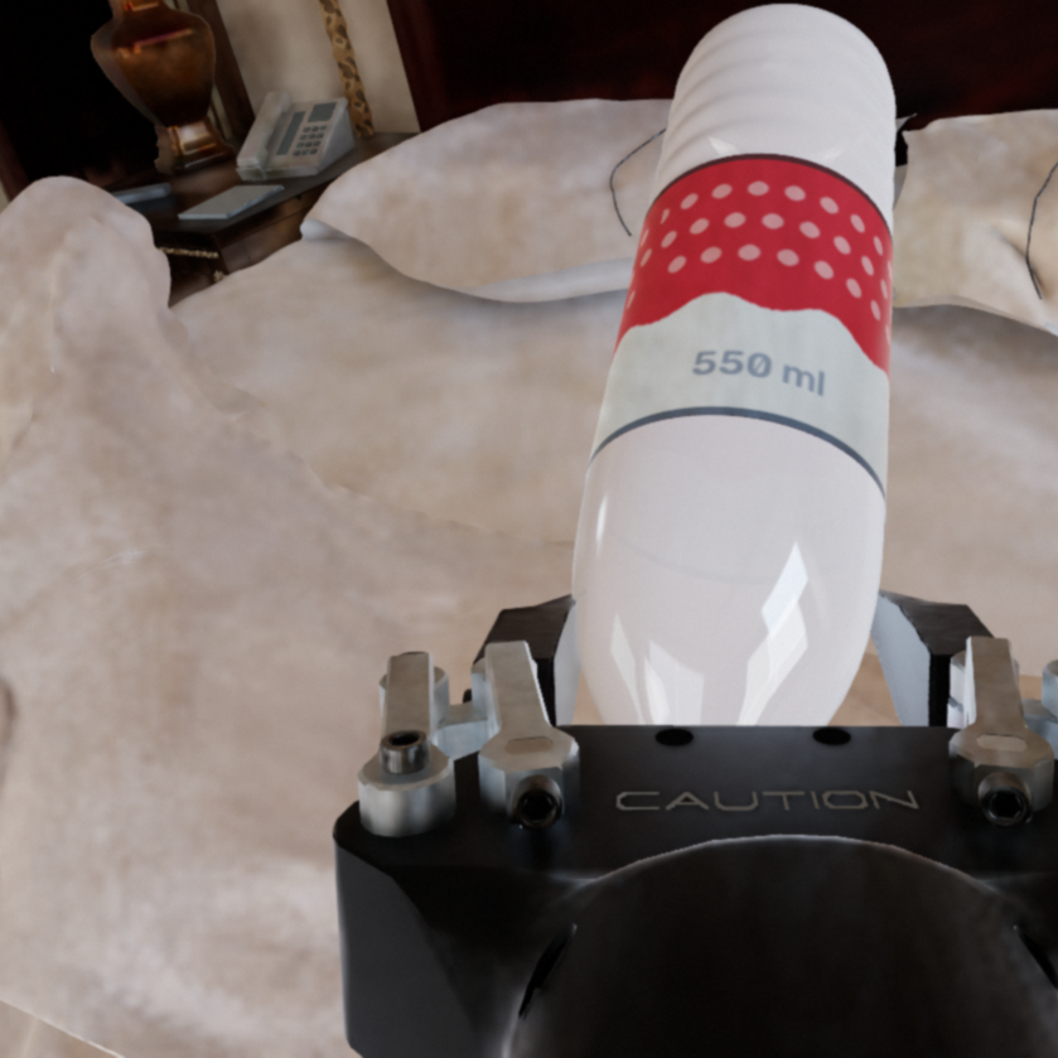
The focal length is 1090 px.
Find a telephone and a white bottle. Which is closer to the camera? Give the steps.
Telephone: pixel (313, 167), depth ≈ 201.9 cm
White bottle: pixel (716, 375), depth ≈ 21.2 cm
Compare the depths: 21.2 < 201.9
Closer: white bottle
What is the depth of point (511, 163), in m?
1.597
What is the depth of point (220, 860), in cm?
39.9
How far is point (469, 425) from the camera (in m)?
1.150
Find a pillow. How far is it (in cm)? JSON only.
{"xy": [438, 202], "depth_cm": 157.8}
